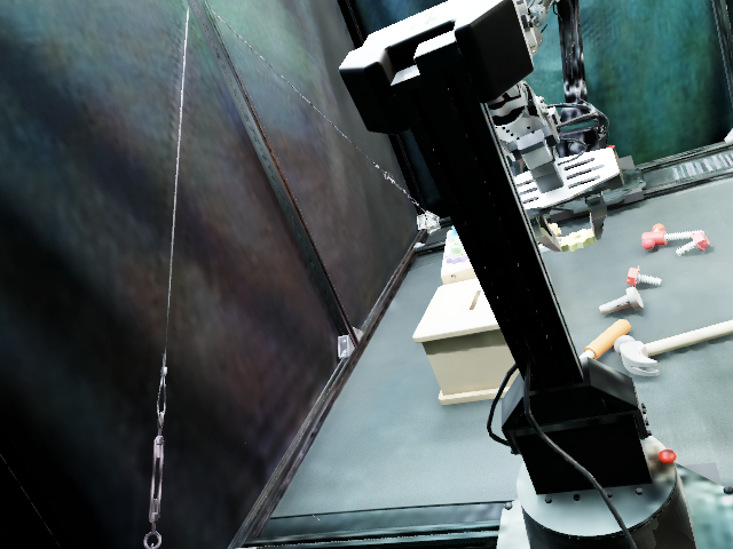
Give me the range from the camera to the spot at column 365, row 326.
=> 116.1 cm.
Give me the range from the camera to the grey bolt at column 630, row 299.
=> 85.6 cm.
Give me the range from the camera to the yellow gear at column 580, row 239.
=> 78.9 cm.
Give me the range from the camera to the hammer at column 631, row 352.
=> 74.4 cm.
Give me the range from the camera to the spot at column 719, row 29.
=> 120.6 cm.
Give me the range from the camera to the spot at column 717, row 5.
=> 119.0 cm.
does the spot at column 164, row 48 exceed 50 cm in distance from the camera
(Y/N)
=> Y.
